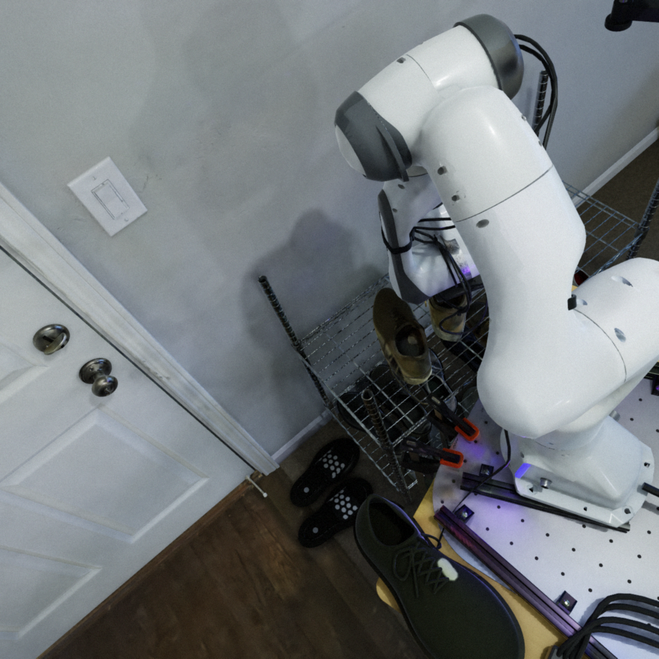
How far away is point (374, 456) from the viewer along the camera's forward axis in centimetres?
184.2

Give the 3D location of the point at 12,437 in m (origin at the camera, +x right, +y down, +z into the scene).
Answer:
(-0.643, 0.219, 1.072)

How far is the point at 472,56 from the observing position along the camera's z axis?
54.4 cm

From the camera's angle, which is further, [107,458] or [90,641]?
[90,641]

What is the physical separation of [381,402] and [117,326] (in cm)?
94.6

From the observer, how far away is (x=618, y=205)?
2160 millimetres

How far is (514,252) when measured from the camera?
51.1 cm

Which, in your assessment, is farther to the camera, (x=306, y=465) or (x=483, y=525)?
(x=306, y=465)

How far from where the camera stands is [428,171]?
21.78 inches

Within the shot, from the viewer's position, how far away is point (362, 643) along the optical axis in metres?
1.570

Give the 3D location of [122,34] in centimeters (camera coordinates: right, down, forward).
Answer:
(-29.3, -41.7, 74.7)

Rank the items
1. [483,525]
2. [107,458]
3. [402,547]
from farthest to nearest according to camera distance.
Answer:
[107,458], [483,525], [402,547]

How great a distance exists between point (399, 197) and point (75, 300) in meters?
0.603

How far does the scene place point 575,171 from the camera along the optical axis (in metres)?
1.992

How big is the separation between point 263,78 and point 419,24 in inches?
15.01

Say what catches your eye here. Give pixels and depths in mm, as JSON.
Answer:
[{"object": "dark green shoe", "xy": [448, 620], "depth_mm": 750}, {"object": "slide sandal", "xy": [343, 498], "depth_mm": 1741}, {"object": "white light switch", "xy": [90, 176], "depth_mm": 833}, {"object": "brown shoe", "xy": [404, 328], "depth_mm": 1371}, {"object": "black clamp", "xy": [416, 464], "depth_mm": 985}, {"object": "wire shelf", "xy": [297, 346], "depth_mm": 1441}]

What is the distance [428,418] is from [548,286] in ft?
1.926

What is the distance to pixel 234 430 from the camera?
156.0cm
